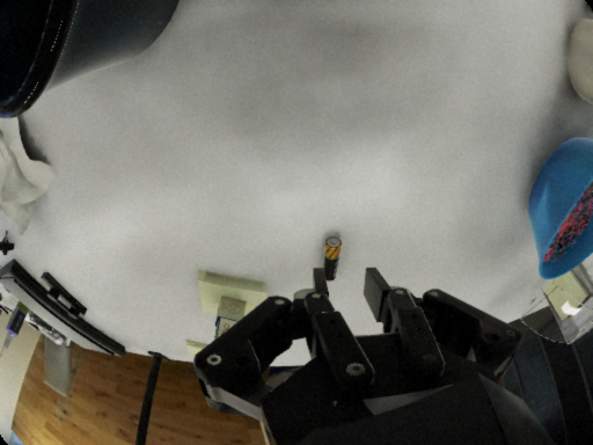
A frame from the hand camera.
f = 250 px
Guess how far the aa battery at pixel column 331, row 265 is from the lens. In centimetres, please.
roughly 22.7 centimetres

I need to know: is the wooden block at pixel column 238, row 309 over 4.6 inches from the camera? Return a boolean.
true

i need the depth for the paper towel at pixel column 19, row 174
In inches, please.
roughly 6.1 inches

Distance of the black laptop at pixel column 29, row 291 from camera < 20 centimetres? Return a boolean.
false

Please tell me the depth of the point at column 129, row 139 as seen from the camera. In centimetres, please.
roughly 15.6 centimetres

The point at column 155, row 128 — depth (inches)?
roughly 6.0 inches

